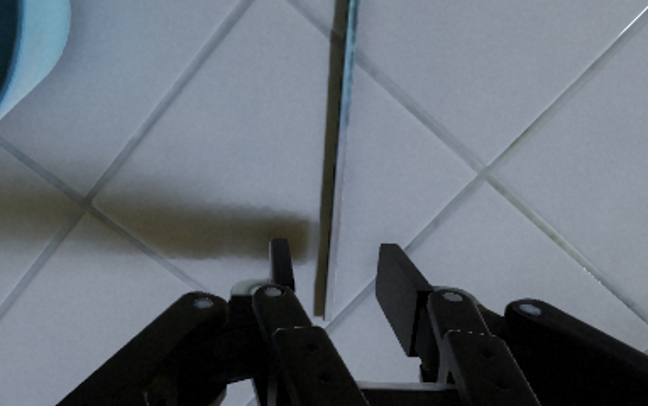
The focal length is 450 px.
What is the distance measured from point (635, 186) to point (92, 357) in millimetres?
234

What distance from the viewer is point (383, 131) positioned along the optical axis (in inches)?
6.93

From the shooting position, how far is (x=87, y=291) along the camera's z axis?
0.181 m

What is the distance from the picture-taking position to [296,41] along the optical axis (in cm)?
16.0

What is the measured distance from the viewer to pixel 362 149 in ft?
0.582

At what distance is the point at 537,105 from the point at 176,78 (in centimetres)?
13.5

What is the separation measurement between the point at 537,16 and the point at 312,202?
10.5 cm

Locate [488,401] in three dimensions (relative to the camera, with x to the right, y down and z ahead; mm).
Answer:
(27, 34, 88)

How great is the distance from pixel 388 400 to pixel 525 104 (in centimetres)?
12.9

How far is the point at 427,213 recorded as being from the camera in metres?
0.191

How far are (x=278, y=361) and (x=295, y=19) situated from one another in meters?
0.115

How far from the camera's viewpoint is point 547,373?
128 millimetres

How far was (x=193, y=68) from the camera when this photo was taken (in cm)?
15.7

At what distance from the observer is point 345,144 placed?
0.565 feet

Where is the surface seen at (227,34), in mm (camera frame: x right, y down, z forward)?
(-36, -62, 155)

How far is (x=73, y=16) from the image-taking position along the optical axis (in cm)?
14.4

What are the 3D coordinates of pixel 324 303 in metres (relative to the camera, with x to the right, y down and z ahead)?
(-0.002, 0.041, 0.195)
